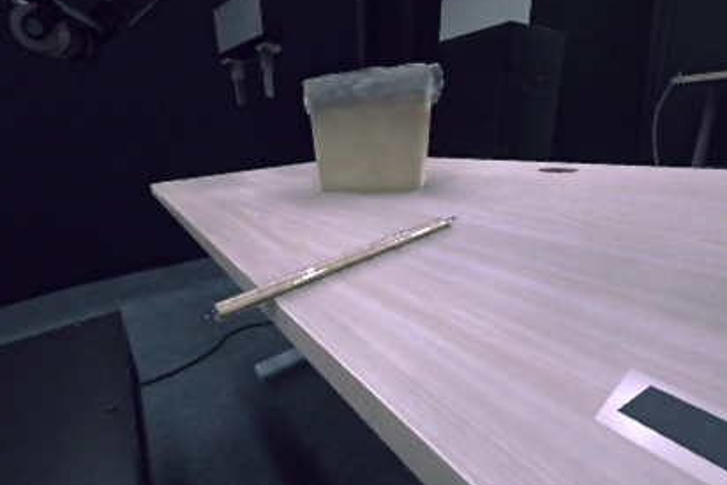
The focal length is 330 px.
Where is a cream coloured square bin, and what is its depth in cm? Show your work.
Location: (352, 154)
Edges: (314, 147), (426, 147)
Size in the image = 426 − 314 = 112 px
Physical size ≈ 14.7 cm
Depth = focal length × physical size / size in the image = 330 × 14.7 / 112 = 43.3 cm
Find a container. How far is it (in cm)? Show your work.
Location: (346, 85)
Edges: (303, 94), (442, 83)
Size in the image = √((442 − 303)² + (94 − 83)²) = 139 px
Physical size ≈ 16.8 cm
Depth = focal length × physical size / size in the image = 330 × 16.8 / 139 = 39.9 cm
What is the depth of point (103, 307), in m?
1.371
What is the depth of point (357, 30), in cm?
161.3
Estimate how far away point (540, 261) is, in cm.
19.6
